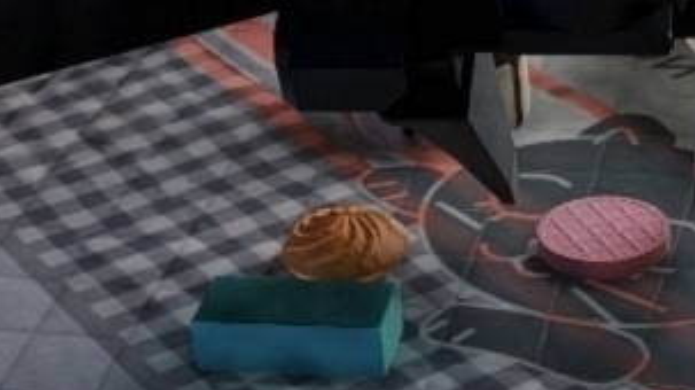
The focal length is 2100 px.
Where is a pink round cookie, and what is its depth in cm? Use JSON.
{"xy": [641, 235], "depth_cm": 69.5}
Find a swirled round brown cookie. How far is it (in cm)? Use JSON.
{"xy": [352, 235], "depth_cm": 68.9}
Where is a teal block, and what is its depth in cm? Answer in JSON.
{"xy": [278, 313], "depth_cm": 63.8}
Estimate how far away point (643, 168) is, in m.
0.751
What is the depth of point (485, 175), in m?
0.671
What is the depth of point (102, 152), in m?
0.777
